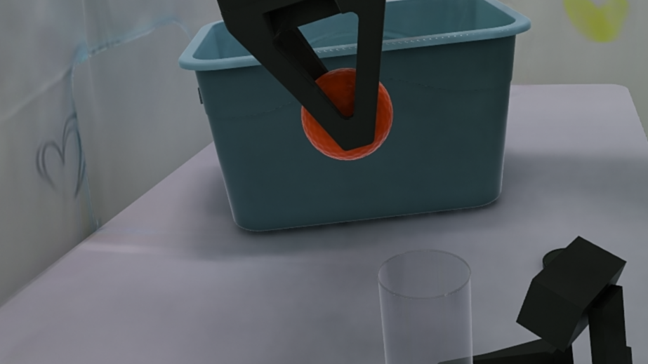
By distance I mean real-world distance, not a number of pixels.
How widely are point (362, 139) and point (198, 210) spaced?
48.9cm

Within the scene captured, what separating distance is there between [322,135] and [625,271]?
363mm

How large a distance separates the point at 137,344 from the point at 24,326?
11.6 cm

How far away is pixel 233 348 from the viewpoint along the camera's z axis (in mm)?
520

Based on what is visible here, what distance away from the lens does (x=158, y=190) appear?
0.828 metres

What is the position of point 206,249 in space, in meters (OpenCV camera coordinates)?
(-0.116, 0.066, 0.674)

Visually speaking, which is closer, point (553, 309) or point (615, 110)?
point (553, 309)

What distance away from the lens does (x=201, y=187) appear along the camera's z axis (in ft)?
2.693

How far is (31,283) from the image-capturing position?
0.649 meters

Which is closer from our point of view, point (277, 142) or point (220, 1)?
point (220, 1)

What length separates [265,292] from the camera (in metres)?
0.588

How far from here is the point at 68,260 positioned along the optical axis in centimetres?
68.5

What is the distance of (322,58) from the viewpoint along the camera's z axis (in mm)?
611

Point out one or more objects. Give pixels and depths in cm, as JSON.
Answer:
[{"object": "clear plastic tube", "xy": [426, 351], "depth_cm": 32.7}]

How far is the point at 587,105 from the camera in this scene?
0.939m

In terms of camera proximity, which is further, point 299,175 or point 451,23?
point 451,23

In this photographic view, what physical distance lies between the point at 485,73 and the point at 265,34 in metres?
0.391

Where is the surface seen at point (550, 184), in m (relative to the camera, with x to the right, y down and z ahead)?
(0.241, 0.003, 0.721)
